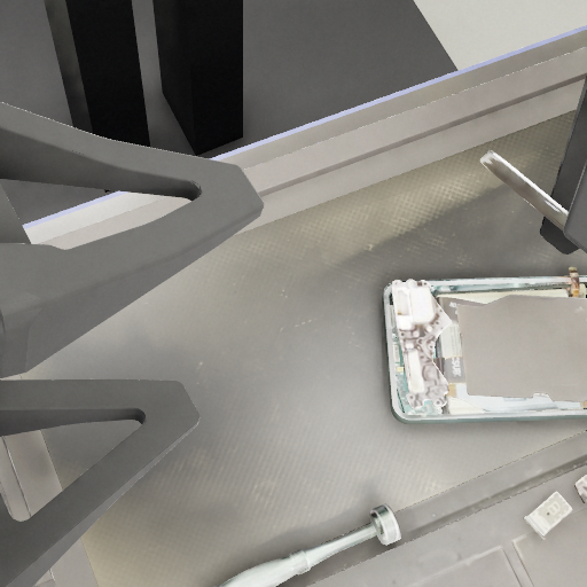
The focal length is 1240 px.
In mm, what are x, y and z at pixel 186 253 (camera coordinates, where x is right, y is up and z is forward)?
(-23, 8, 266)

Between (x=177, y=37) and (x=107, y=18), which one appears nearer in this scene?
(x=107, y=18)

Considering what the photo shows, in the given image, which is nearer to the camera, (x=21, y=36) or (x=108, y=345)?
(x=108, y=345)

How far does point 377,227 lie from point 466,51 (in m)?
0.998

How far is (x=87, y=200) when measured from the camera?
1.171 metres

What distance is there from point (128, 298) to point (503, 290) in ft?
1.167

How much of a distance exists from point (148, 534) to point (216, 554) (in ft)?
0.100

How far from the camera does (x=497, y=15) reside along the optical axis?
1.571m

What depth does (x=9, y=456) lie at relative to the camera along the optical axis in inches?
21.39

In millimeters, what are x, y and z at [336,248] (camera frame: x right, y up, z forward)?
(21, 22, 597)

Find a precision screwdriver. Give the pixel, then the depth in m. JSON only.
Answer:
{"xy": [278, 569], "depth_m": 0.522}

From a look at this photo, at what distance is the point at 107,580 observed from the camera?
0.528m

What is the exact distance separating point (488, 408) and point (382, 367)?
5.2cm

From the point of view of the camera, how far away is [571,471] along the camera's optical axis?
0.551 meters

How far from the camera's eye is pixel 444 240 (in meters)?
0.601

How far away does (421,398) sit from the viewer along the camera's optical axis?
21.90 inches

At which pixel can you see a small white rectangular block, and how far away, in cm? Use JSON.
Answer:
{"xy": [556, 513], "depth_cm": 54.1}

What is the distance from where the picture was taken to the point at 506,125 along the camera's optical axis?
62.9cm
